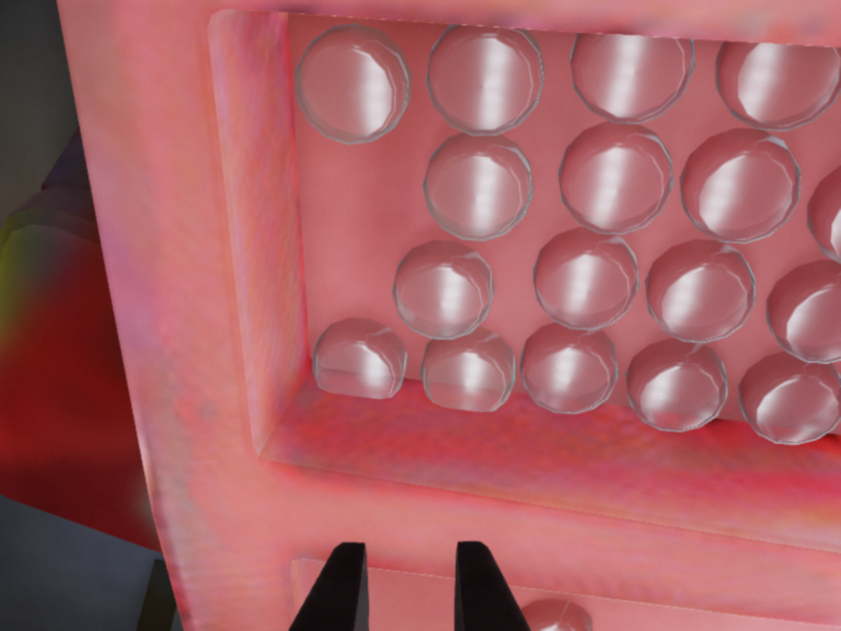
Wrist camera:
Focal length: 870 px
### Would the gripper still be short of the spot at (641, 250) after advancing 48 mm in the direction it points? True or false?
False.

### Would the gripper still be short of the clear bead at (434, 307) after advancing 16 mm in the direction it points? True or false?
True.

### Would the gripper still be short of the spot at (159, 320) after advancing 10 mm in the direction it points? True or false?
True.

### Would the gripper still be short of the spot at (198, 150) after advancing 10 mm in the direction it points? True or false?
True.

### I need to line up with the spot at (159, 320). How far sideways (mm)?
Left 32 mm.

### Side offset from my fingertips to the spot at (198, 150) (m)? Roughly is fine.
Left 0.02 m.

